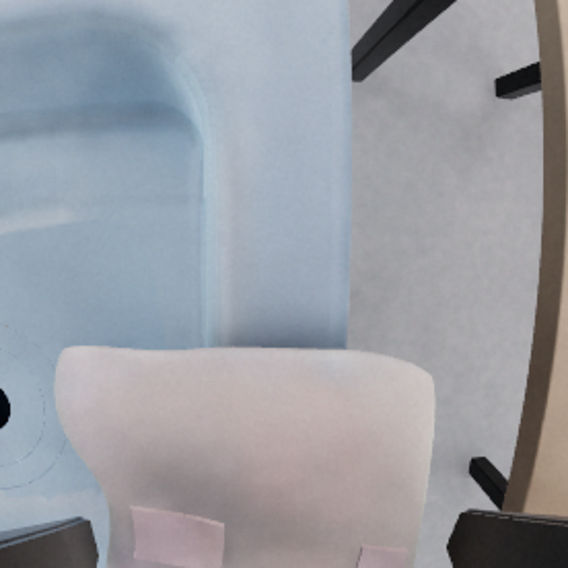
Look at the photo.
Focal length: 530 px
### Which is further into the scene, point [29, 192] or point [521, 439]?
point [521, 439]

### How far into the scene is point [322, 262], counting from the camera? [centimeters] No need to be exact. Just the number.
10

### Seen from the camera, which is farther off, point [110, 231] or point [85, 363]?
point [110, 231]

### Point [311, 326] is how far from the camera? [centimeters] No need to be exact. Just the number.
10

### Tell me if point [97, 445] is beyond 20 cm from the camera. (Y/N)
N.

### Let me check the distance from point [322, 262] to point [29, 192]. [centimeters] No need to be exact. Just the number.
9

